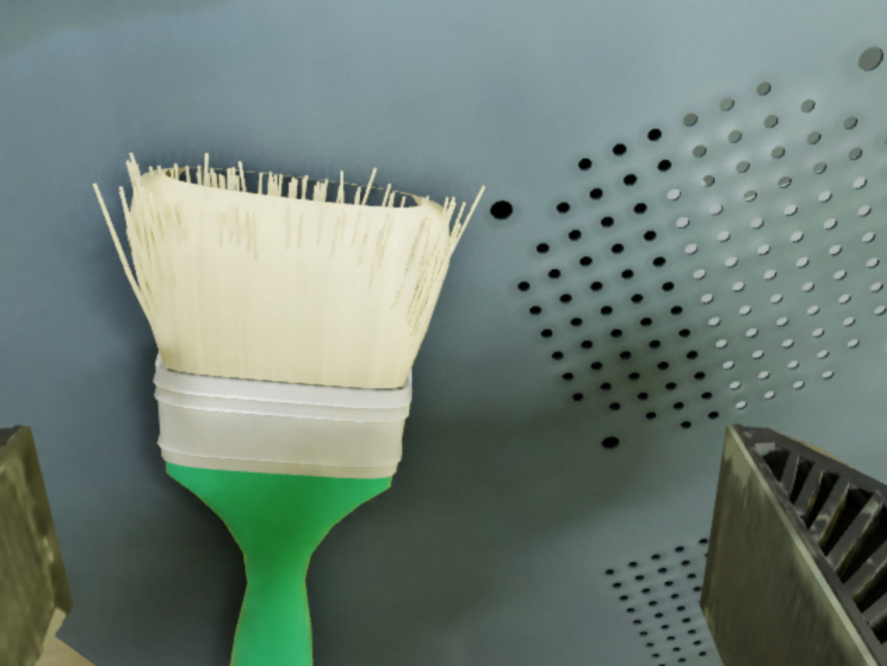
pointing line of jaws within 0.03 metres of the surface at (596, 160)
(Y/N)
N
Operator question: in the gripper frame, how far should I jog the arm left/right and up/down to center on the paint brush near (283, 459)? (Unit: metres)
To center the paint brush near (283, 459) on the tool axis, the gripper moves 0.030 metres left and 0.036 metres down.
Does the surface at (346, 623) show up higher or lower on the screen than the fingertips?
In the photo, the surface at (346, 623) appears lower than the fingertips.
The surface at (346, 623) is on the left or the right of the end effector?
Horizontally, the surface at (346, 623) is offset from the gripper to the left.
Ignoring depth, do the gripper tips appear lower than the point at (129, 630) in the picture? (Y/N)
N.
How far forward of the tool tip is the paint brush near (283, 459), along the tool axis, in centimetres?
The forward distance from the fingertips along the gripper's pointing direction to the paint brush near (283, 459) is 5.8 centimetres.
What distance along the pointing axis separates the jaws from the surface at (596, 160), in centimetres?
In the pointing direction, the distance still to close between the jaws and the surface at (596, 160) is 5.9 centimetres.
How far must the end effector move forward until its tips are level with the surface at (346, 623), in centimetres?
Projected onto the approach axis, the distance from the fingertips to the surface at (346, 623) comes to 9.3 centimetres.
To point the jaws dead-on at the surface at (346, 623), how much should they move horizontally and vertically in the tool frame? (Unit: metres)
To line the gripper up with the surface at (346, 623) in its own frame, it should move 0.025 metres left and 0.114 metres down.
